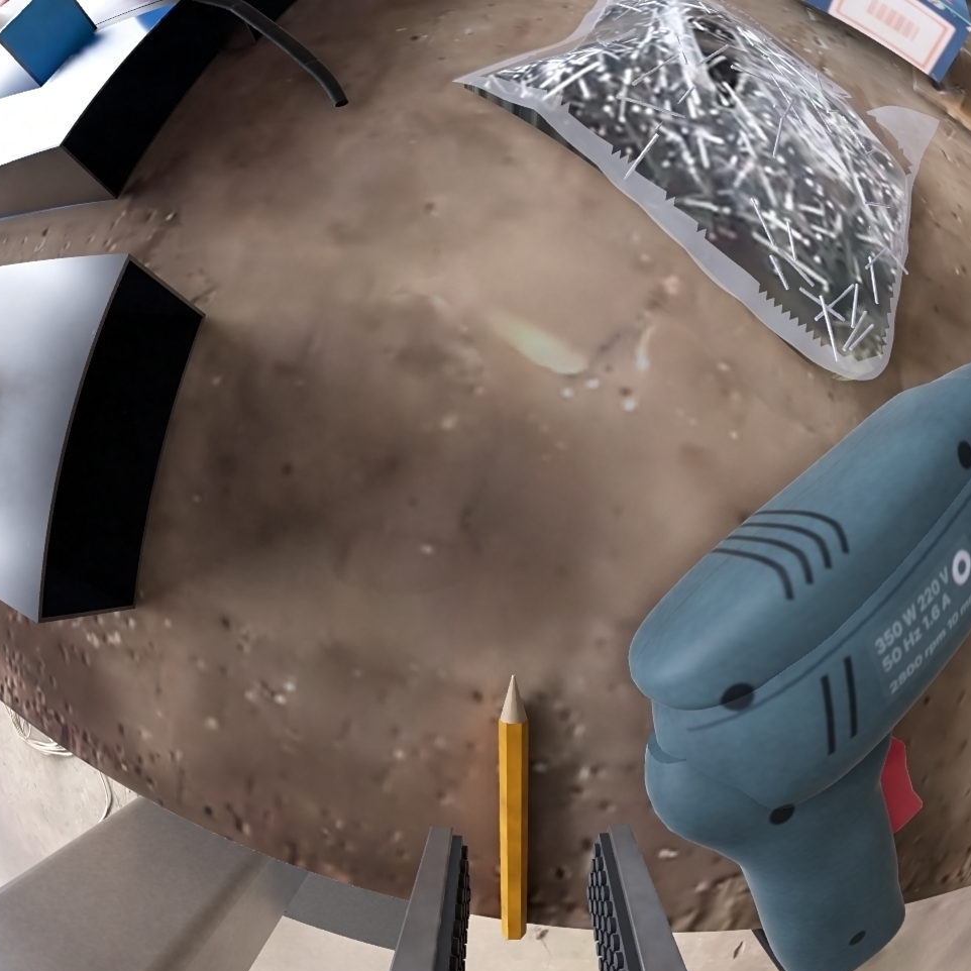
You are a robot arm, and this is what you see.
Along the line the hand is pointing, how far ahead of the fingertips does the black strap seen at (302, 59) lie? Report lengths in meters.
0.074m.
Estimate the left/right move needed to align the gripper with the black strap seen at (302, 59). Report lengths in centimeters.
Left: 8.2cm.
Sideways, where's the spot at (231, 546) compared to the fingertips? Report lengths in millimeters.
Left: 83mm.
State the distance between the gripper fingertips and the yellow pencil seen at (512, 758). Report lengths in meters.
0.035m.
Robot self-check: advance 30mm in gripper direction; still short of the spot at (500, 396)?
Yes.
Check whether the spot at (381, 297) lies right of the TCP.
No.
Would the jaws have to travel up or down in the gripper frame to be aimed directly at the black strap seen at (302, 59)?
Up.
